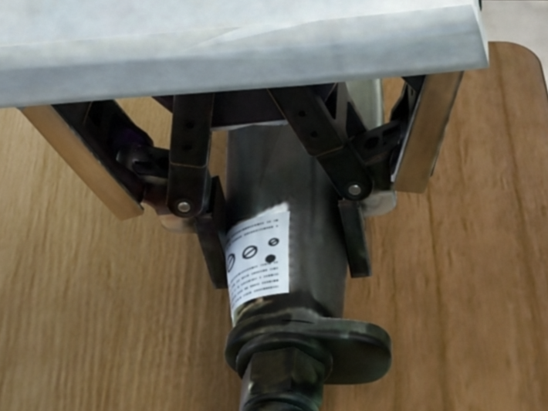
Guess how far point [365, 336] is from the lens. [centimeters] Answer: Approx. 42.5 cm.
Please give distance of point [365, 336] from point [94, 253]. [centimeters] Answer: Approx. 14.8 cm.
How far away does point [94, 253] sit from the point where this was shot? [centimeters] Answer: Approx. 53.2 cm.
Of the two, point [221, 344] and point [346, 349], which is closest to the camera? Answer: Point [346, 349].
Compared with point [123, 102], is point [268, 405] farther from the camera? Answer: No.
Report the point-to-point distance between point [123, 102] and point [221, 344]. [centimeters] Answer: Approx. 14.1 cm.
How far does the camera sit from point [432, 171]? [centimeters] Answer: Approx. 42.8 cm.
